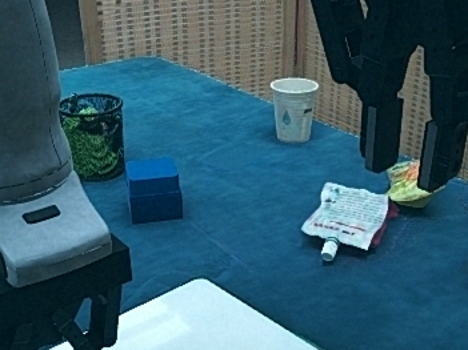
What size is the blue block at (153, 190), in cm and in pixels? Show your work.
Actual size ≈ 8.2 cm
Opposite edges: (149, 158), (157, 220)
Apparent size = √((157 − 149)² + (220 − 158)²) = 63 px
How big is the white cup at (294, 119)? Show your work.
Actual size ≈ 10.4 cm
Opposite edges: (294, 78), (294, 143)
Apparent size = 143 − 78 = 65 px
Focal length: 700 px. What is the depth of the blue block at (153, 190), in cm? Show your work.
Depth = focal length × actual size ÷ apparent size = 700 × 8.2 ÷ 63 = 91.1 cm
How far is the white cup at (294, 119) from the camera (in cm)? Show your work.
Depth = focal length × actual size ÷ apparent size = 700 × 10.4 ÷ 65 = 112.0 cm
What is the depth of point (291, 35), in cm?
164.6
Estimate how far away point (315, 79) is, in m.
1.650
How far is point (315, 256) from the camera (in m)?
0.796
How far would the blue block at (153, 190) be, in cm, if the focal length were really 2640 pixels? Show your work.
Depth = focal length × actual size ÷ apparent size = 2640 × 8.2 ÷ 63 = 343.6 cm
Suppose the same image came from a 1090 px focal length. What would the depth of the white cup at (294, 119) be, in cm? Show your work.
Depth = focal length × actual size ÷ apparent size = 1090 × 10.4 ÷ 65 = 174.4 cm
